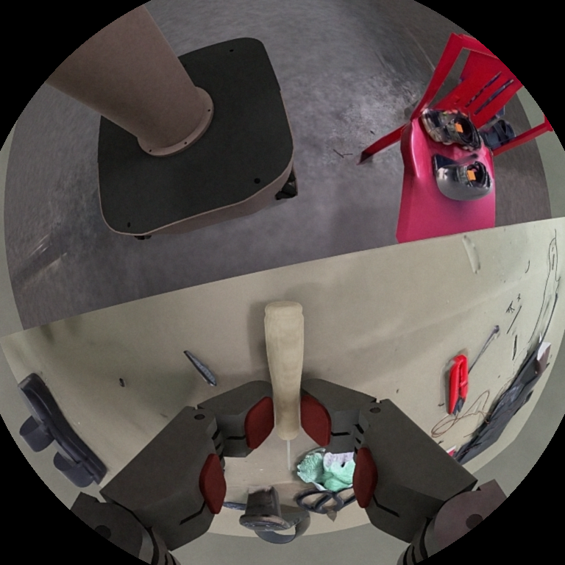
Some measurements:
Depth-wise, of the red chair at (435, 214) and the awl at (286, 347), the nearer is the awl.
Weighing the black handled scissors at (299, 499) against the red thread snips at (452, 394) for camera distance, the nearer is the red thread snips.
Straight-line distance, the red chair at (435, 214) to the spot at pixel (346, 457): 46 cm.
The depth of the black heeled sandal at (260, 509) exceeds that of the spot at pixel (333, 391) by 4 cm.
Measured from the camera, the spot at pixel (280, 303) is 12 cm away.
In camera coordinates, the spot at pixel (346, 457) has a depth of 15 cm.
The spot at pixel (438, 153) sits 33 cm from the camera.
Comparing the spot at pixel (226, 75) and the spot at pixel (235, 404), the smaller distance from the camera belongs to the spot at pixel (235, 404).
